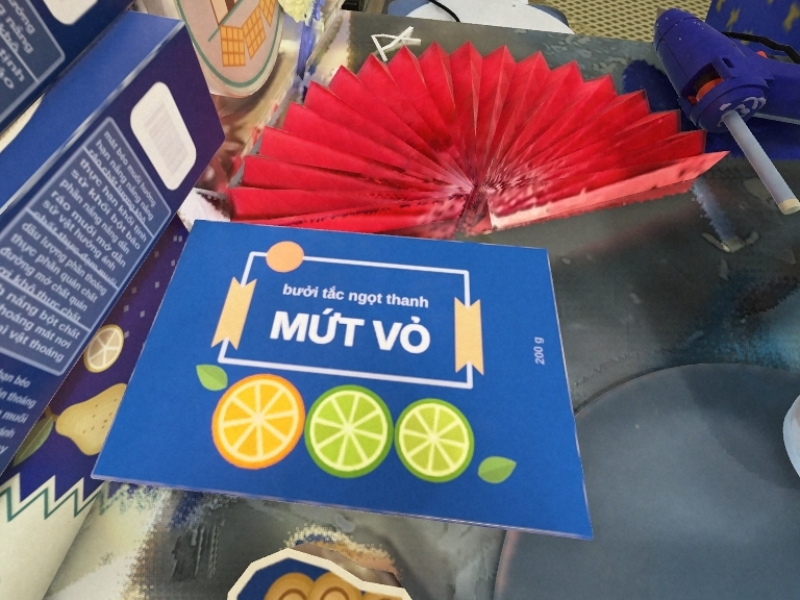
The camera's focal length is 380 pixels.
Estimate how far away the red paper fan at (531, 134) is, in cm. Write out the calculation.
Actual span ≈ 27.3 cm
Edge pixels: (261, 139), (707, 131)
Span in the image = √((707 - 261)² + (139 - 131)²) = 446 px
Depth = focal length · actual span / span in the image = 380 · 27.3 / 446 = 23.3 cm
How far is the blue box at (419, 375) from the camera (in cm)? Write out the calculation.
Actual span ≈ 13.9 cm
Edge pixels: (144, 341), (570, 394)
Span in the image = √((570 - 144)² + (394 - 341)²) = 429 px
Depth = focal length · actual span / span in the image = 380 · 13.9 / 429 = 12.3 cm
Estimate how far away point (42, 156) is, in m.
0.088
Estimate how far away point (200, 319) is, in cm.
13.0
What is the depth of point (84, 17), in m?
0.105
